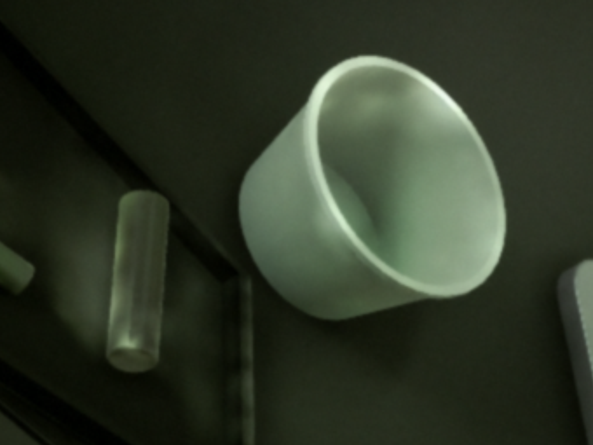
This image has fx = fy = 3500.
[request] Estimate how far from the lens point column 25, row 374 is. Report lengths in centimeters.
[reply] Roughly 79.0 cm from the viewpoint.
[request] I'm wondering how far the grey cylinder near column 147, row 212 is from the cup near column 363, row 147. Report lengths in centimeters.
[reply] I'd say 8.4 cm.
[request] How far from the camera would you say the grey cylinder near column 147, row 212 is (centimeters)?
[reply] About 83.1 cm from the camera.
[request] From this vantage point, how far off is the cup near column 363, row 147 (centimeters)?
[reply] Somewhere near 89.4 cm.
[request] Would you say point column 135, row 290 sits under 40 cm away from the camera? (Y/N)
[reply] N.
[request] camera to point column 386, row 316 distance pls
Report lengths in centimeters.
[reply] Close to 89.4 cm.
